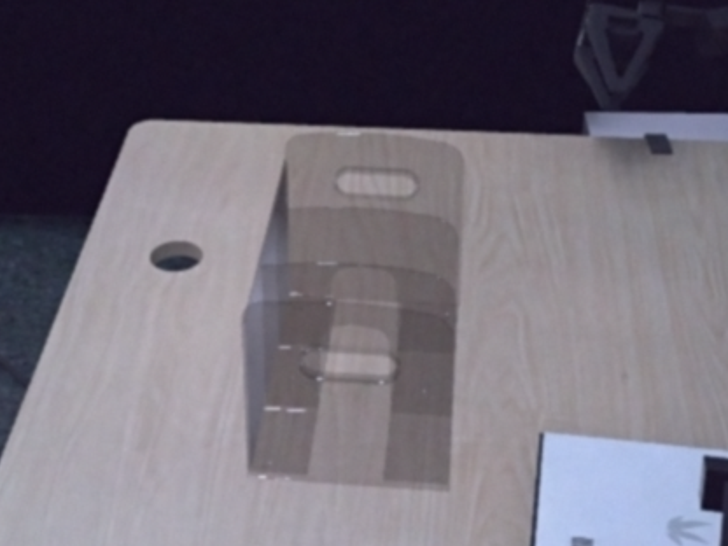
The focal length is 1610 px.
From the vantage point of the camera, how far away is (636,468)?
1076 millimetres

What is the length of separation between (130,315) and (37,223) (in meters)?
1.417

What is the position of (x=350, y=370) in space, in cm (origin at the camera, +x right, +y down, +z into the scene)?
(-1.0, 7.4, 123.3)

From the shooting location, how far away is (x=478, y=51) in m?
2.562

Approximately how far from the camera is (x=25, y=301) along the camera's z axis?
245.8 cm

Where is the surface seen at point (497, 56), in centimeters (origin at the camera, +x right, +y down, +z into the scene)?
(21.2, -34.3, 256.4)

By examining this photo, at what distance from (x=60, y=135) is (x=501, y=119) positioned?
719 millimetres

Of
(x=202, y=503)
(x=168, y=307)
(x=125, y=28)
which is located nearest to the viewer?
(x=202, y=503)

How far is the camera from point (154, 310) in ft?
4.257

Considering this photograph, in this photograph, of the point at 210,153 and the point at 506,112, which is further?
the point at 506,112

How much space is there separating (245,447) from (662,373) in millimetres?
327

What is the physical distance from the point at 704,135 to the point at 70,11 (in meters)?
1.041

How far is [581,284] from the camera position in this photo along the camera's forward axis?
1341 mm

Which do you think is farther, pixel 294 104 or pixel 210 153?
pixel 294 104

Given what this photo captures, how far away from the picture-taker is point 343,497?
1.107 m

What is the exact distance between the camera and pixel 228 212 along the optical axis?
143.2 cm

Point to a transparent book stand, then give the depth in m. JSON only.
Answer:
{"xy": [398, 301], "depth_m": 1.125}

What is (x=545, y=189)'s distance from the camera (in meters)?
1.474
